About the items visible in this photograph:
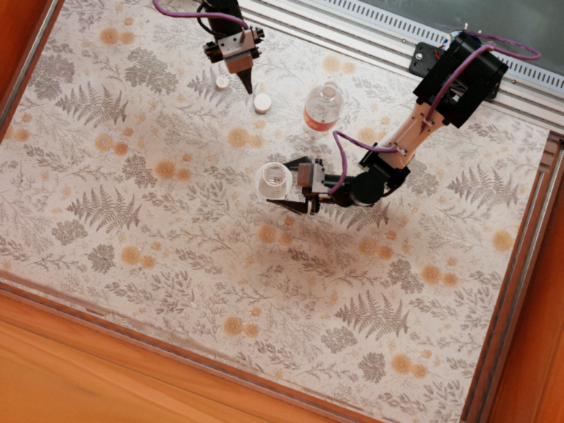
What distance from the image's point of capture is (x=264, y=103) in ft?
3.819

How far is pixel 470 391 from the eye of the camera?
1.133 m

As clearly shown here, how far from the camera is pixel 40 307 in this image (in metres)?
1.121

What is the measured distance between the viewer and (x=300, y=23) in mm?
1201

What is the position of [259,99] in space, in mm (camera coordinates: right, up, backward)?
(-48, 241, -1165)

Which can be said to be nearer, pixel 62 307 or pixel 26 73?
pixel 62 307

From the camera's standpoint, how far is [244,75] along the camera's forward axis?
0.924 m

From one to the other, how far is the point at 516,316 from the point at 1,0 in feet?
4.132

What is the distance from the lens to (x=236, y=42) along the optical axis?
85.3cm

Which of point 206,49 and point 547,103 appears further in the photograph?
point 547,103

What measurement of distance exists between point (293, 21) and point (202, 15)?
447 mm

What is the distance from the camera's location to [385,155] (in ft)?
3.208

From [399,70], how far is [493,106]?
22.0 centimetres

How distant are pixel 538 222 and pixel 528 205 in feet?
0.198

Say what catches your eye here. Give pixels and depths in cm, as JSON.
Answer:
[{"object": "clear bottle", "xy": [273, 186], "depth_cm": 93.4}]

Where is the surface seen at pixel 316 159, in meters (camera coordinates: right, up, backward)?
(0.065, 0.097, -1.011)

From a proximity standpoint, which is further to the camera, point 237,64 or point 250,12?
point 250,12

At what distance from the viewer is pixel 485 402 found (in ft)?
3.791
